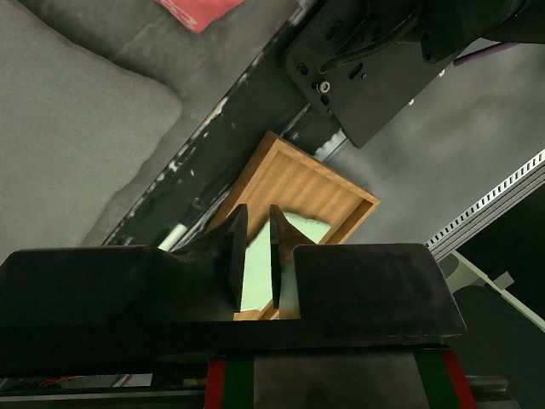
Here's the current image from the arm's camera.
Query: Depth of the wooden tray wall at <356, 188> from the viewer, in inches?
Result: Around 11.2 in.
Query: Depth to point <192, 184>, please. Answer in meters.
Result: Around 0.242 m.
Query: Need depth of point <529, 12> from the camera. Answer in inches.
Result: Around 4.0 in.
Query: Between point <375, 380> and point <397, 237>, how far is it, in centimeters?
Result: Around 45.9 cm.
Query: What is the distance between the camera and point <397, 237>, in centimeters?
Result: Around 43.1 cm.
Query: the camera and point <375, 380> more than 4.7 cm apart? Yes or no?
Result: No.
